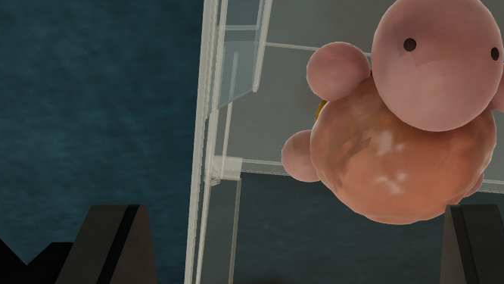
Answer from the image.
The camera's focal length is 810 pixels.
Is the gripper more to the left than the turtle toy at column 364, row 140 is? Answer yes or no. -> Yes
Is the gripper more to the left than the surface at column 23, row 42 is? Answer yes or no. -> No
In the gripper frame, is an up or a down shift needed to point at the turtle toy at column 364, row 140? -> Down
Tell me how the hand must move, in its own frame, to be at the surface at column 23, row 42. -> Left: 78 mm; down: 16 mm; forward: 103 mm
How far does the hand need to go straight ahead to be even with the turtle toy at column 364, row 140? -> 74 mm
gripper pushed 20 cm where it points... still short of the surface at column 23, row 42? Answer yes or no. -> No
